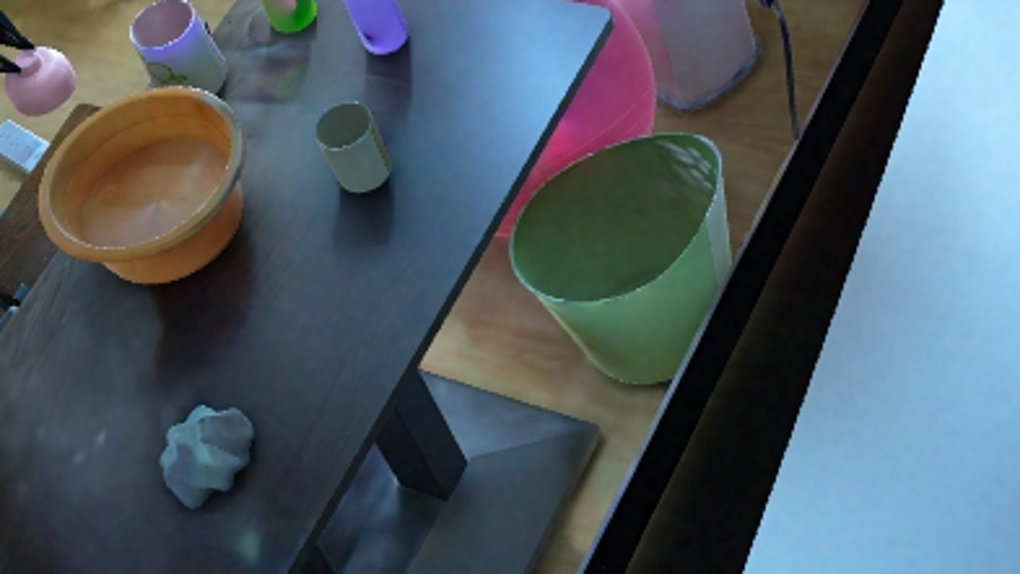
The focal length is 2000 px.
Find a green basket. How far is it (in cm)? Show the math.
Position in the image: (639, 198)
Endpoints: (574, 340), (677, 132)
Apparent span = √((677 − 574)² + (340 − 132)²) = 232 px
Physical span ≈ 36.9 cm
Distance = focal length × physical span / apparent span = 2000 × 36.9 / 232 = 318.1 cm
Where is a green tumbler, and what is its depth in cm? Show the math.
Position in the image: (349, 157)
Endpoints: (333, 106), (375, 189)
Apparent span = √((375 − 333)² + (189 − 106)²) = 93 px
Physical span ≈ 12.4 cm
Distance = focal length × physical span / apparent span = 2000 × 12.4 / 93 = 266.7 cm
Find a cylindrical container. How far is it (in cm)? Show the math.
Position in the image: (164, 24)
Endpoints: (145, 68), (210, 36)
Apparent span = √((210 − 145)² + (68 − 36)²) = 72 px
Physical span ≈ 10.4 cm
Distance = focal length × physical span / apparent span = 2000 × 10.4 / 72 = 288.9 cm
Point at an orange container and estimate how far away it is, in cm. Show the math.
Position in the image: (125, 183)
Endpoints: (142, 90), (142, 282)
Apparent span = 282 − 90 = 192 px
Physical span ≈ 27.5 cm
Distance = focal length × physical span / apparent span = 2000 × 27.5 / 192 = 286.5 cm
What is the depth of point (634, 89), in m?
3.273
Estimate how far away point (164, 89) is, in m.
2.782
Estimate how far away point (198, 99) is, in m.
2.745
